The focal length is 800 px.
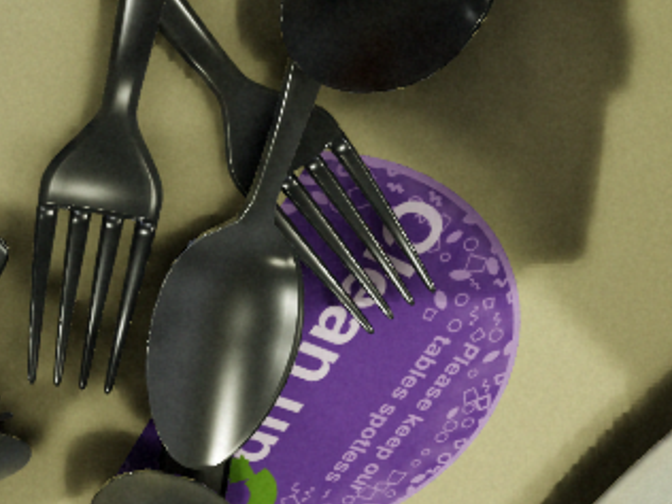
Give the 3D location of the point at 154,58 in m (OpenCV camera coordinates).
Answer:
(-0.035, -0.039, 0.152)

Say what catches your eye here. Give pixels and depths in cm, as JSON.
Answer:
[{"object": "metal fork", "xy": [111, 139], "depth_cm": 15.1}]

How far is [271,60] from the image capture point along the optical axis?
0.521ft

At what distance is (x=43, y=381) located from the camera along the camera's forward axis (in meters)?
0.181

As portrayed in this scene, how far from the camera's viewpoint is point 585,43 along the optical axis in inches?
6.92

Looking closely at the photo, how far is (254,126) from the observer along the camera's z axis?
16.0cm

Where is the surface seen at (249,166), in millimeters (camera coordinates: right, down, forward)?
(-18, -18, 166)

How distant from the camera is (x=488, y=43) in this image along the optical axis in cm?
17.0

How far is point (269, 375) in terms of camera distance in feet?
0.608

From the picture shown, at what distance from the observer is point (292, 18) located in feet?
0.466

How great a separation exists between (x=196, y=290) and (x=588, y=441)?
0.145m

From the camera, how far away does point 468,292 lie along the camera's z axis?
202 millimetres

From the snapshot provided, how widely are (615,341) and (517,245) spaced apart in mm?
53
